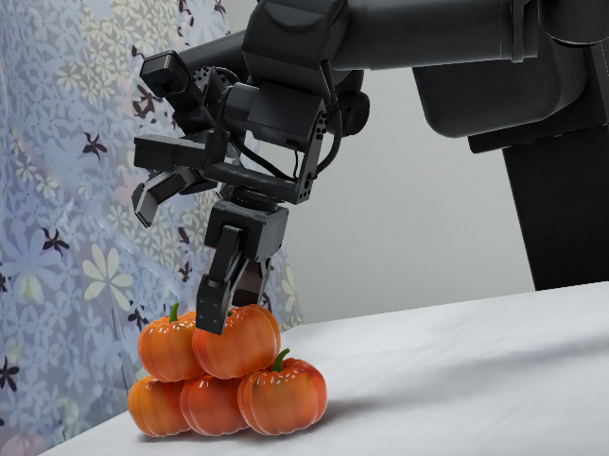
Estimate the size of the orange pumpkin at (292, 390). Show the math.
Real size ≈ 8.5 cm
Opposite edges: (245, 421), (320, 372)
Size in the image = sqrt((320 - 245)^2 + (421 - 372)^2) = 90 px
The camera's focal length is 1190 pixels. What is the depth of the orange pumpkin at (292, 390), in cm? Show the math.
Distance from the camera = focal length * real size / size in the image = 1190 * 8.5 / 90 = 112.4 cm
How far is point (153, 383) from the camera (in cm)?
124.6
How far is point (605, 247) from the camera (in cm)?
157.4
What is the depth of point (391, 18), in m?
1.083
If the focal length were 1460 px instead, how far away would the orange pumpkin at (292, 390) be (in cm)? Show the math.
Distance from the camera = focal length * real size / size in the image = 1460 * 8.5 / 90 = 137.9 cm
